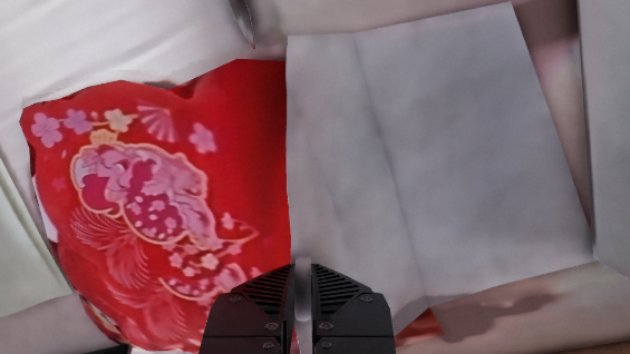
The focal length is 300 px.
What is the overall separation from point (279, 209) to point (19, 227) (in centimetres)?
22.5

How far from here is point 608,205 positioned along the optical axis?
19.3 centimetres

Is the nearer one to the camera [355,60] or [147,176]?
[355,60]

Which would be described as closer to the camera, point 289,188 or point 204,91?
point 289,188

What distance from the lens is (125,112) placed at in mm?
223

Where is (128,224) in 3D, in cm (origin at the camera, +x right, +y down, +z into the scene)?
(-15.3, 3.9, 24.3)

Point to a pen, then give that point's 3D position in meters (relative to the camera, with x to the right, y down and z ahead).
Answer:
(238, 2), at (-0.050, -0.114, 0.192)

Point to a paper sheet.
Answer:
(377,131)

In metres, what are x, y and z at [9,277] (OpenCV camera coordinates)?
(-0.274, 0.090, 0.264)

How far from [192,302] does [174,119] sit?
156mm

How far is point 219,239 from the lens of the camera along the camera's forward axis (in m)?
0.241

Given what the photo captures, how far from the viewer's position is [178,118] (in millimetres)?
220

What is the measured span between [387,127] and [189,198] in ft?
0.526

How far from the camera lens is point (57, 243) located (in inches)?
9.99

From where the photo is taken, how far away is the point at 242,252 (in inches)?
9.52

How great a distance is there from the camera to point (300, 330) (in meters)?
0.167

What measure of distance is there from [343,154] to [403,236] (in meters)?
0.079

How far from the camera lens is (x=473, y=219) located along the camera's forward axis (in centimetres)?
22.1

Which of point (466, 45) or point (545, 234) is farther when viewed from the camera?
point (545, 234)
